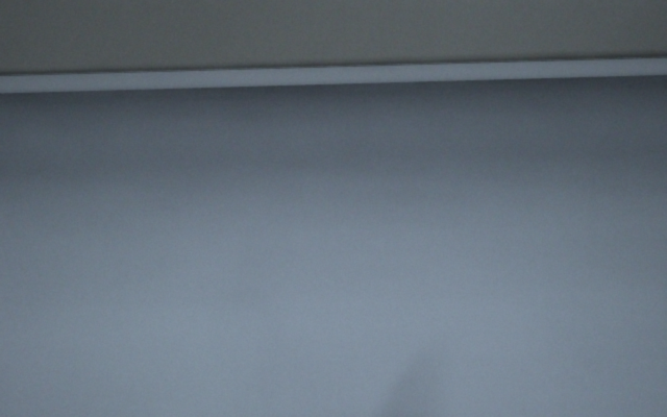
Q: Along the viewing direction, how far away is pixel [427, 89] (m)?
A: Roughly 0.127 m from the viewpoint.
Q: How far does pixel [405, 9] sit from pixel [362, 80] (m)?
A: Around 0.029 m.
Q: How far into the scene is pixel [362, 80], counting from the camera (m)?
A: I'd estimate 0.119 m.
